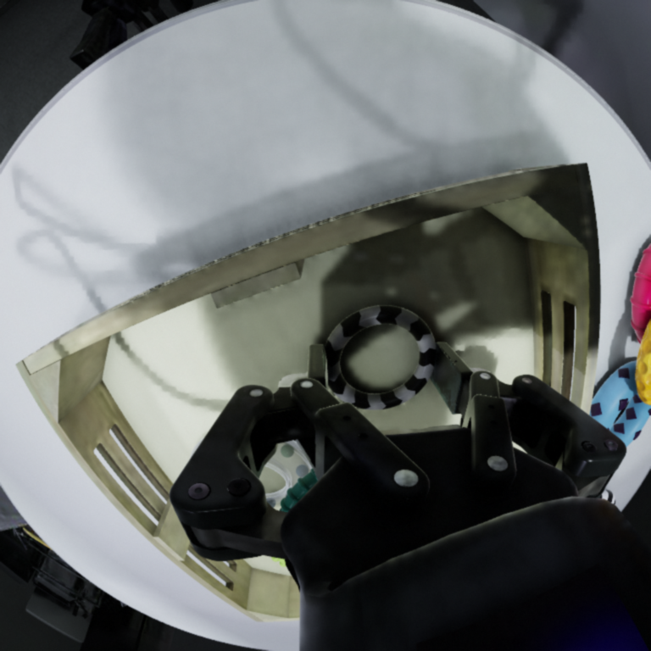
Need to know if the point at x=531, y=411 is further from the camera than the point at x=536, y=275.
=> no
closer to camera: the point at x=147, y=313 or the point at x=520, y=358?
=> the point at x=147, y=313
Tell me the distance between the camera and the point at x=477, y=303. Give it in cm.
=> 15.8 centimetres
Checking: how far is the point at x=625, y=128 from my camera right now (cm)?
=> 12.1 centimetres
How far away does the point at x=245, y=117 sit from the point where this was shot (cm)?
=> 12.7 centimetres
How far is the point at x=531, y=411 from the point at x=625, y=128 (cm)?
=> 21.1 centimetres
For the log: distance between the point at x=520, y=358 and the point at x=477, y=303 (cm)?
=> 5.1 centimetres
